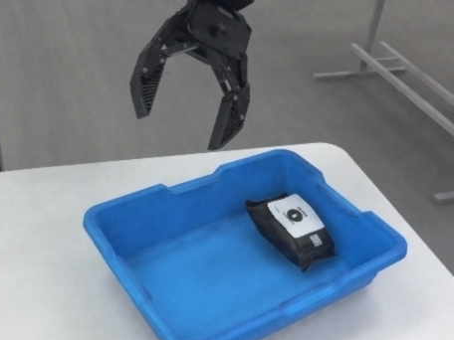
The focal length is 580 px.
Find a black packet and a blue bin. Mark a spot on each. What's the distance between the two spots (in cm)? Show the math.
Black packet: pixel (310, 238), depth ≈ 72.9 cm
Blue bin: pixel (174, 249), depth ≈ 74.2 cm
Gap across the image ≈ 17.2 cm
Depth gap = 74.2 - 72.9 = 1.3 cm
Total distance = √(gap across the image² + depth gap²) = √(17.2² + 1.3²) = 17.2 cm
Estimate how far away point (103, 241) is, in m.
0.630
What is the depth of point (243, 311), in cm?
66.8
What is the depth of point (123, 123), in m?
2.397
